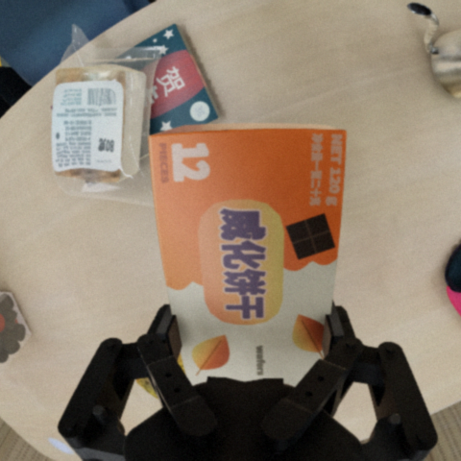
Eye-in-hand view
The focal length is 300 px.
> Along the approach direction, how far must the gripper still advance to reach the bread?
Close to 2.0 inches.
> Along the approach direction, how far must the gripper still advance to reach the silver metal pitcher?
Close to 3.0 inches.
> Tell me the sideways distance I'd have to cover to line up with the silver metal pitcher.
Roughly 6.5 inches to the right.
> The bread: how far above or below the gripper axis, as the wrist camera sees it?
Just 4.2 inches up.
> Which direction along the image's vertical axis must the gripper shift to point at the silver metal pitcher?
The gripper should go up.
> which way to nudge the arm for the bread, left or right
left
